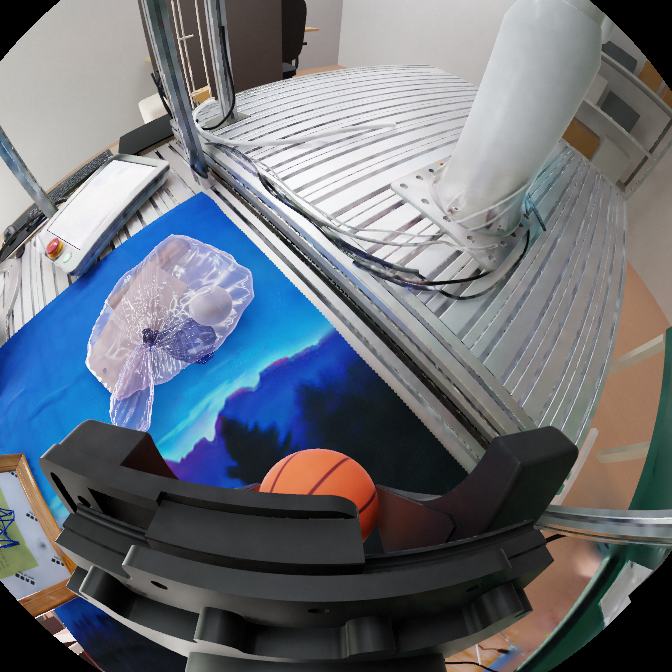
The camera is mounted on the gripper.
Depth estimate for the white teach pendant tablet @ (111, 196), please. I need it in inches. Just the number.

16.6

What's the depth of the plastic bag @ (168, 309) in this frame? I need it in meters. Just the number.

0.327

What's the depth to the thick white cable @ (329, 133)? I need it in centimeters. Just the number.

45.3

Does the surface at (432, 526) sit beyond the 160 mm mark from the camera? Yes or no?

no

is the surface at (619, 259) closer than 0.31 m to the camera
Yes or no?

no

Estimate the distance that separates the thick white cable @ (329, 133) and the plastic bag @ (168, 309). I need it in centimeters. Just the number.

42.9

